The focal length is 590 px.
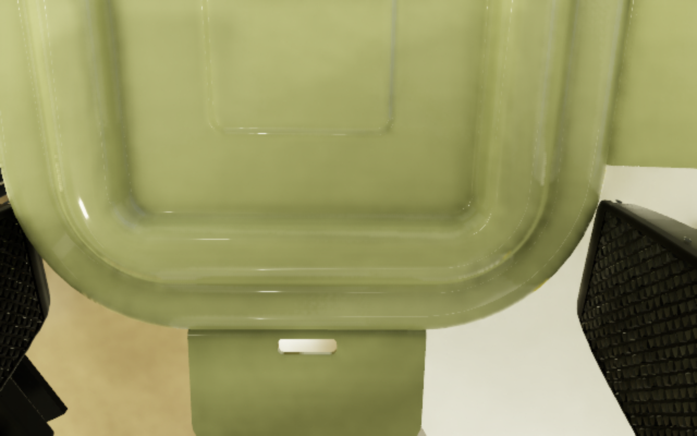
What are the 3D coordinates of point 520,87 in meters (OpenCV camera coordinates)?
(0.024, -0.018, 0.083)

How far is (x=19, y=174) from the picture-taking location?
9.3cm

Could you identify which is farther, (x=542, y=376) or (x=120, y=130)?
(x=542, y=376)

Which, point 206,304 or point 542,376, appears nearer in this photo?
point 206,304

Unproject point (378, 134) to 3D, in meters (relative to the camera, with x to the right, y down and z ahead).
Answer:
(0.005, -0.013, 0.089)

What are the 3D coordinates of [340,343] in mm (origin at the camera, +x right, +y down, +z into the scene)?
(-1, 22, 104)

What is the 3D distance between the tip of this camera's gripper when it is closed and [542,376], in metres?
0.171

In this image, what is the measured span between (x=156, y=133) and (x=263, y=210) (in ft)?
0.065

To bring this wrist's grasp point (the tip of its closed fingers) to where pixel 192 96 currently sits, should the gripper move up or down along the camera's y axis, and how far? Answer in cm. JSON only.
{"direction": "up", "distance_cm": 2.5}

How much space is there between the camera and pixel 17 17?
85 millimetres

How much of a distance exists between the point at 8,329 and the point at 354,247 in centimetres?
5.9

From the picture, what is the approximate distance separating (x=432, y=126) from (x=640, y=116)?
32 mm

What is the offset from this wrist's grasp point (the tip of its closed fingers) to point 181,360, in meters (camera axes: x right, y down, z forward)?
(-0.308, 0.261, 1.007)

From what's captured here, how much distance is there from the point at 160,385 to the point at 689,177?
3.573ft

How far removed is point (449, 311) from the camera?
101 mm

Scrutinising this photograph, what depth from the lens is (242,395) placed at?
103 mm

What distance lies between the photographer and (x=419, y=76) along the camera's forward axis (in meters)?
0.087

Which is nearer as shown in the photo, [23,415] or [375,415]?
[375,415]

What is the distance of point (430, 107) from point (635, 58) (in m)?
0.032

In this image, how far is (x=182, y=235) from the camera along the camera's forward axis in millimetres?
90

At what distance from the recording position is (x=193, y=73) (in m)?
0.086

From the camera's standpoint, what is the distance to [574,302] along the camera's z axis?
229 millimetres

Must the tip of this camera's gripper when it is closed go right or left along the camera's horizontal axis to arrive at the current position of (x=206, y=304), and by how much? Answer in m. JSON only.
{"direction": "left", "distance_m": 0.017}

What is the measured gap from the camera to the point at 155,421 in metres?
1.156

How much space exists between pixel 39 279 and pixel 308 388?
5.2cm
